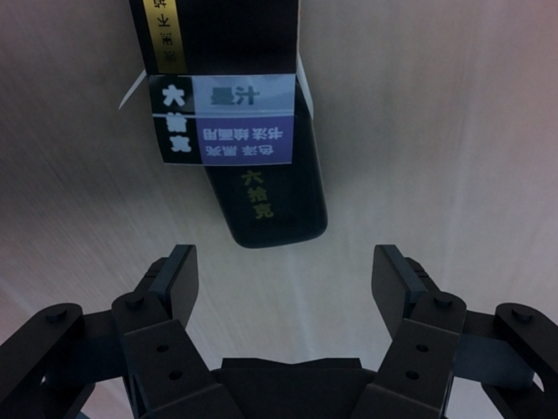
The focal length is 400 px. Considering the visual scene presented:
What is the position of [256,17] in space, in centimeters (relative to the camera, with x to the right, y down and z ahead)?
(-0.7, -5.7, 11.8)

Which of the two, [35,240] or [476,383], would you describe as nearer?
[35,240]

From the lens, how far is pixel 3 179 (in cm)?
19.9

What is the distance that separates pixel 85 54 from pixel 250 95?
7.5cm

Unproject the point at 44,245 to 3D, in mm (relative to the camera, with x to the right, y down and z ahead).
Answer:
(-138, 21, 232)

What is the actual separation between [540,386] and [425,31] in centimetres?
36.0

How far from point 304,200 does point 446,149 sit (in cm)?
7.4

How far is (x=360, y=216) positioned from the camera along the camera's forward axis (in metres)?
0.217

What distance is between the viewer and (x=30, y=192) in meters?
0.205

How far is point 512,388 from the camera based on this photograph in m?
0.103

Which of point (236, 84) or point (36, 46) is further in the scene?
point (36, 46)

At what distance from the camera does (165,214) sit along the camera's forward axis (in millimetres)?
216

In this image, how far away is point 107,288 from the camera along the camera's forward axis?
260mm

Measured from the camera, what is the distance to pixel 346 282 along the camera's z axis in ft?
0.842

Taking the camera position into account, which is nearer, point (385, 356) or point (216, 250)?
point (385, 356)

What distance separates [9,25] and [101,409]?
14.63 inches

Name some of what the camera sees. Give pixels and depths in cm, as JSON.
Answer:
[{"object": "black box", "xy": [207, 46], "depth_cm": 12.3}]

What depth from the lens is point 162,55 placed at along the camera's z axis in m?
0.125
